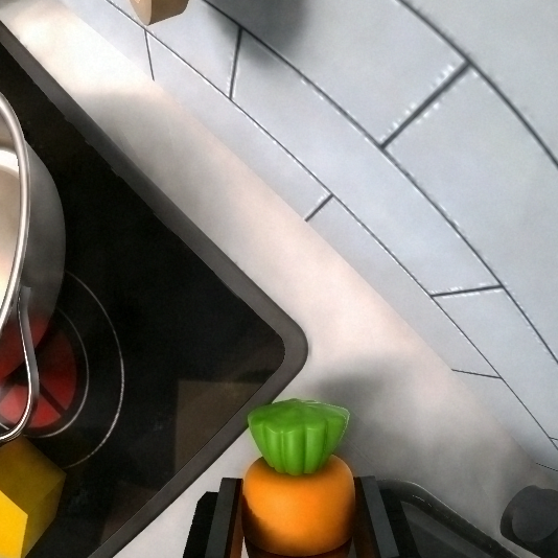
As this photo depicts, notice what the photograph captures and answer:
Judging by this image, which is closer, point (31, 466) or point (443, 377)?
point (31, 466)

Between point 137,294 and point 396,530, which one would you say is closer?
point 396,530

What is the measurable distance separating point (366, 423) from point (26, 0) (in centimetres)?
29.9

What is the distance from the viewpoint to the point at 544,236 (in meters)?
0.06

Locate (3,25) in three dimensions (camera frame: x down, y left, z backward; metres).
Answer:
(-0.143, 0.160, -0.137)

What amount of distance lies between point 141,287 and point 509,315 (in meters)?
0.13

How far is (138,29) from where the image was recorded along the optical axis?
12.0 centimetres

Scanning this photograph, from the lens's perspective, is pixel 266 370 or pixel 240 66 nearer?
pixel 240 66

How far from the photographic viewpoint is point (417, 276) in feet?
0.40

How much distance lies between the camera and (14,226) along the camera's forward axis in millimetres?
130

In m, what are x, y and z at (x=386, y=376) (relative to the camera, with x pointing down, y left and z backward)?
(0.043, -0.047, -0.157)

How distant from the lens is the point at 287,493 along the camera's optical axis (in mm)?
94

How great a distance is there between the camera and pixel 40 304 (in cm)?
10.9

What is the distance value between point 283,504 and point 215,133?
0.467 feet

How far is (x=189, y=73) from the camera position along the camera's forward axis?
4.85 inches

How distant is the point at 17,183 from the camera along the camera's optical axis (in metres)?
0.13

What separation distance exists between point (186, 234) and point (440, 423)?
14.4cm

